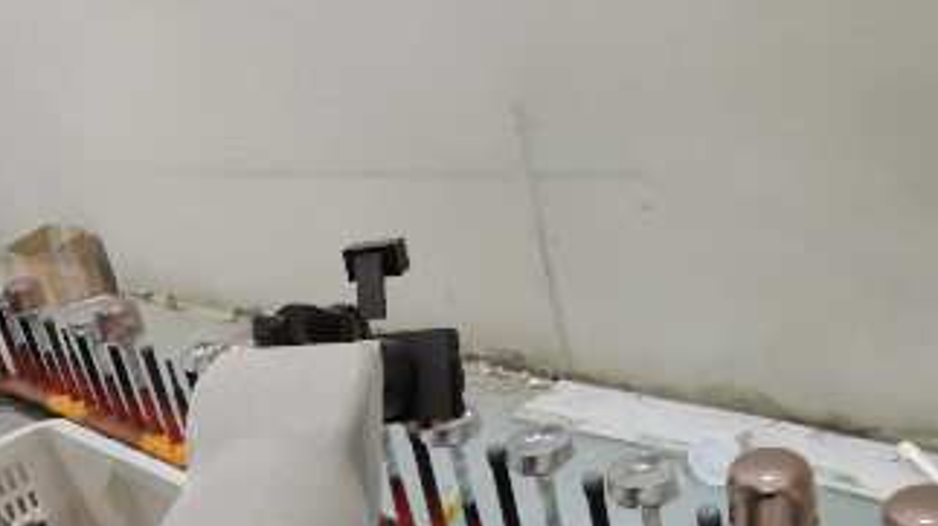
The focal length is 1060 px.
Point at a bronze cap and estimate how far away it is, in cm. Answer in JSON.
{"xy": [776, 489], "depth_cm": 63.4}
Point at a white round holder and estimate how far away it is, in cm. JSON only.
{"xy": [710, 454], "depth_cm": 105.5}
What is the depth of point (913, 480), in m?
0.980
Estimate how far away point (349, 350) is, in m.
0.588
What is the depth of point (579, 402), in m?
1.276
